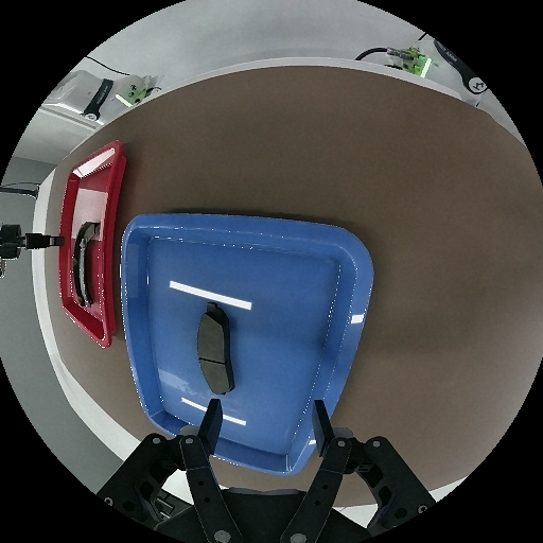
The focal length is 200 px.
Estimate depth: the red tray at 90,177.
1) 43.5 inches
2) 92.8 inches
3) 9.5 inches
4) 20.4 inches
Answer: 3
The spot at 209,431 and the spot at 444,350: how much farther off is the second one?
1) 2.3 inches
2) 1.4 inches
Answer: 1
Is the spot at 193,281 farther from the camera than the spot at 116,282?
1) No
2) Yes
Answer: 1
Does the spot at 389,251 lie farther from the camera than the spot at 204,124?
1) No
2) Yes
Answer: 1
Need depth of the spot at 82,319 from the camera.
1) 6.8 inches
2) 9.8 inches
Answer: 2
